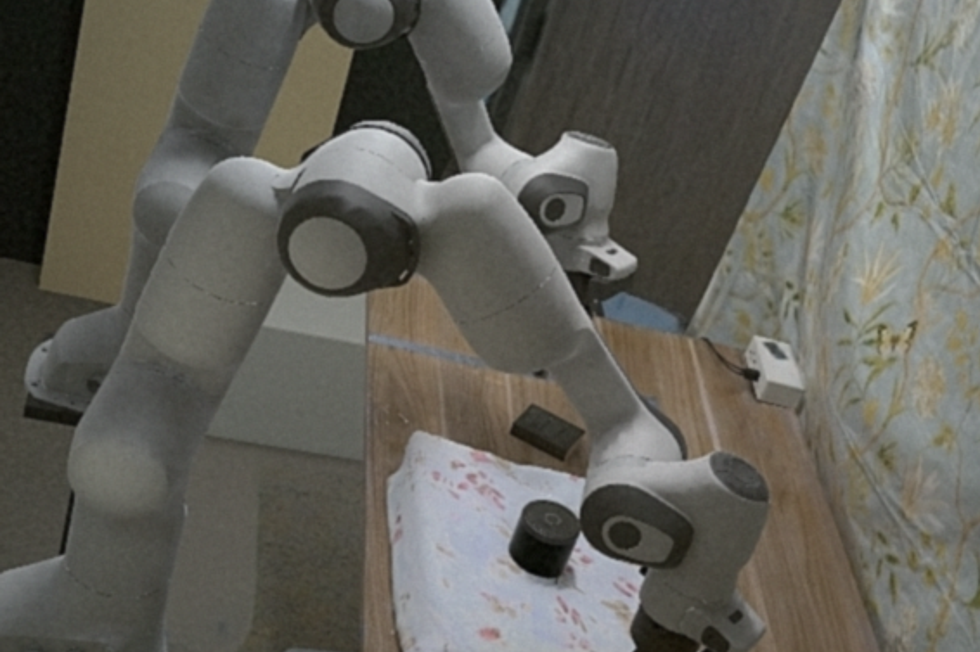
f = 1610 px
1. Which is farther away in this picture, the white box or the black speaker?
The white box lies farther out.
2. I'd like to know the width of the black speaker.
I'd put it at 0.08 metres.
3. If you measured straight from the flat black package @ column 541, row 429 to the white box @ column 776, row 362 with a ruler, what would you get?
~0.53 metres
